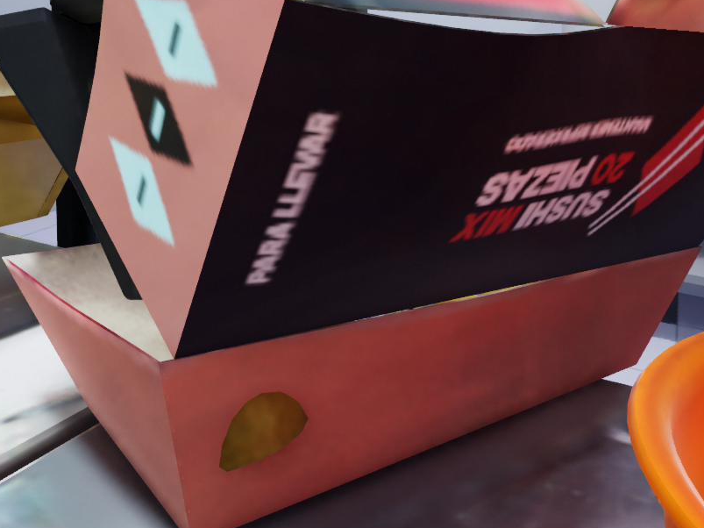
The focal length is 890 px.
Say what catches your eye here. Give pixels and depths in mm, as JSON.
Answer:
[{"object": "open red box", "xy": [212, 188], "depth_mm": 167}]

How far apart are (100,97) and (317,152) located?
5.2cm

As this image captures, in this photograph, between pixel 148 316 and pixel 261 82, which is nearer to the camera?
pixel 261 82

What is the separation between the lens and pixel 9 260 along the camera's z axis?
262 millimetres

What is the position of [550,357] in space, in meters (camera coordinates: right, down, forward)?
(0.066, 0.031, 0.293)

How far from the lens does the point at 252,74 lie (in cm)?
15.2

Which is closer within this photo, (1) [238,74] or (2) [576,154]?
(1) [238,74]

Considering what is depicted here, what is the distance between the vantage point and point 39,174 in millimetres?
378

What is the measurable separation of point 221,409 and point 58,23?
0.346ft

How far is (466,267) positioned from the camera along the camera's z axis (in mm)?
227

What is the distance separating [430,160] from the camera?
0.588 ft

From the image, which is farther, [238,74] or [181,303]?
[181,303]

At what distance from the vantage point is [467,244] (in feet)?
0.704

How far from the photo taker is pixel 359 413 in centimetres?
23.7

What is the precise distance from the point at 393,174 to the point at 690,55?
9.6 cm

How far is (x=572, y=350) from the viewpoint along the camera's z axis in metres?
0.302

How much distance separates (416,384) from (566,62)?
0.103 m

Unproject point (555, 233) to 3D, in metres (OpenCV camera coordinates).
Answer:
(0.056, -0.008, 0.241)
